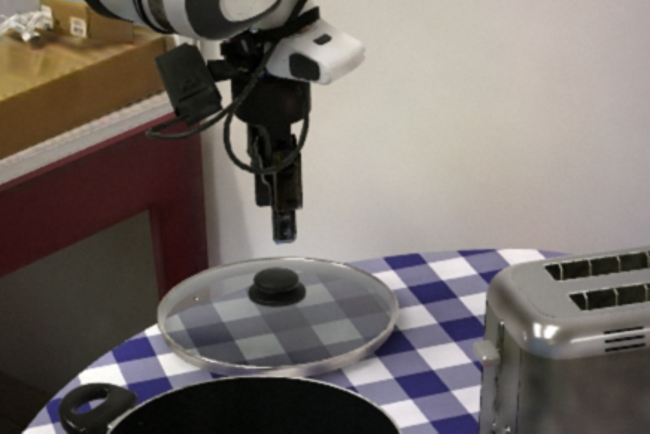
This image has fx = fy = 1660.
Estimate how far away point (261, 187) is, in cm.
163.8
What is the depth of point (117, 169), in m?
2.302
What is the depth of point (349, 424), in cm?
136.9
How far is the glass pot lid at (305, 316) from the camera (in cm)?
168.1
